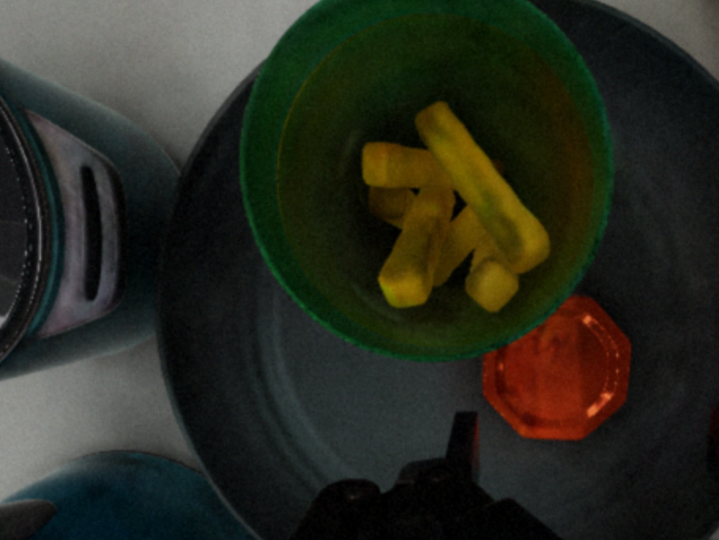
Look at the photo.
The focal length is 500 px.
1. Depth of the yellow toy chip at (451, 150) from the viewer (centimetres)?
~14.3 cm
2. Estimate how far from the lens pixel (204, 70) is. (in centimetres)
~25.9 cm
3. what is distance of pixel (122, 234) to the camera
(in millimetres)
~173 mm
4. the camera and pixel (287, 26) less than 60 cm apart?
yes
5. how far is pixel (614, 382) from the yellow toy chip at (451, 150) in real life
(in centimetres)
~12.0 cm
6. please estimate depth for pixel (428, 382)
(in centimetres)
~22.3 cm
